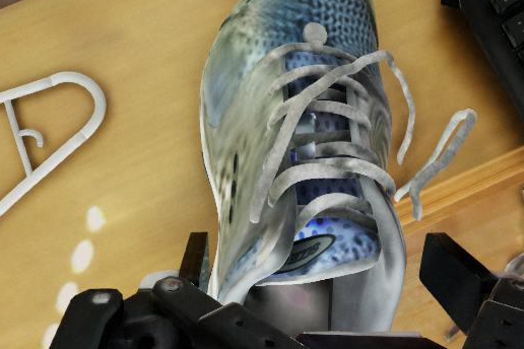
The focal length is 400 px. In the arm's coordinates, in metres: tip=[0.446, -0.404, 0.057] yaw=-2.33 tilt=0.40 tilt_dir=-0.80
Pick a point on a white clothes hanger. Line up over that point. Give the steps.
White clothes hanger: at (78, 137)
Spot straight below the gripper: (287, 234)
Error right in the image ≈ -0.126 m
Error up in the image ≈ 0.058 m
Image right, in the arm's axes = (cos(yaw), sin(yaw)) = (cos(-2.33), sin(-2.33)) = (-0.688, -0.725)
Image up, in the arm's axes = (-sin(yaw), cos(yaw)) = (0.725, -0.688)
Move = error right * image right + error up * image up = -0.126 * (-0.688, -0.725) + 0.058 * (0.725, -0.688) = (0.129, 0.051) m
Target = tip + move = (0.446, -0.404) + (0.129, 0.051) = (0.575, -0.353) m
Distance to move = sqrt(0.129^2 + 0.051^2) = 0.139 m
Already lined up (within 0.02 m)? 0.139 >= 0.02, so no
